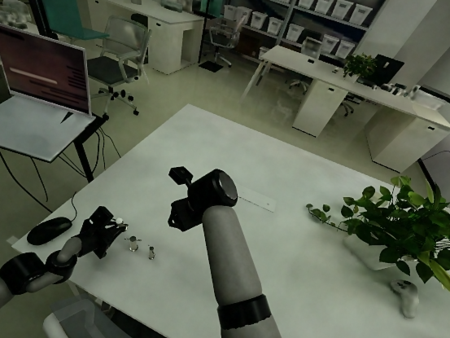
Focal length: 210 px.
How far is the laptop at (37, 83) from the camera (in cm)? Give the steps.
Real size ≈ 39.7 cm
Opposite edges: (16, 153), (51, 38)
Size in the image = √((51 - 16)² + (153 - 38)²) = 120 px
Distance = focal length × real size / size in the image = 210 × 39.7 / 120 = 69.5 cm
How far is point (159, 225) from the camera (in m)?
0.763
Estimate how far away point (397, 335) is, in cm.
66.8
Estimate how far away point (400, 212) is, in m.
0.729
